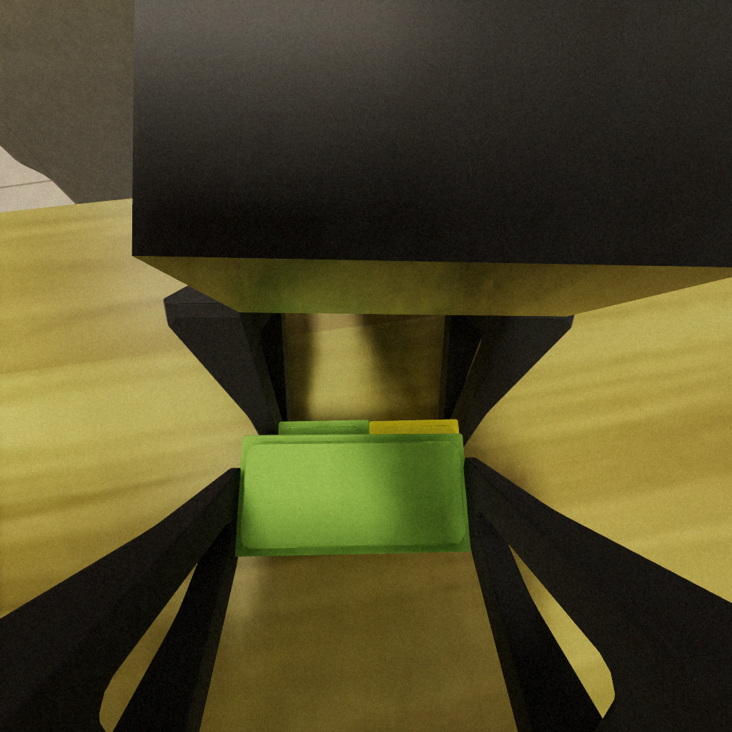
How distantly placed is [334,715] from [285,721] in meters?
0.018

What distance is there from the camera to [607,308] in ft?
0.639

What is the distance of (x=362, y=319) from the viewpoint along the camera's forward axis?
18.8 cm

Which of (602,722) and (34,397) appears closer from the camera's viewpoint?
(602,722)

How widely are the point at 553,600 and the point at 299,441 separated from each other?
129mm

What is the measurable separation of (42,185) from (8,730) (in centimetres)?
144.7

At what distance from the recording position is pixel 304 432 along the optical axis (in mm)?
129

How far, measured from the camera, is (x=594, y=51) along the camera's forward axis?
0.084 ft

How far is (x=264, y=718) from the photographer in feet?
0.464

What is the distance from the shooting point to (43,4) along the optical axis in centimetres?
19.8

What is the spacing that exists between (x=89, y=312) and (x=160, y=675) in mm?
163

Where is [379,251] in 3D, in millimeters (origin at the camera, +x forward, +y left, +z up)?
(25, -1, 7)

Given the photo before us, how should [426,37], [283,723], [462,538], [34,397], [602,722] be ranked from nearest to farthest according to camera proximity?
[426,37], [602,722], [462,538], [283,723], [34,397]

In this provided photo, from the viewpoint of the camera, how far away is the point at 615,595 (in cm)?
5.1

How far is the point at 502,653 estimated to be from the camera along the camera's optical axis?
0.280 feet

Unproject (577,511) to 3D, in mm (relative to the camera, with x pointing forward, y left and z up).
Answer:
(166, -92, -63)

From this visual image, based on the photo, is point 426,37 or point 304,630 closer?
point 426,37
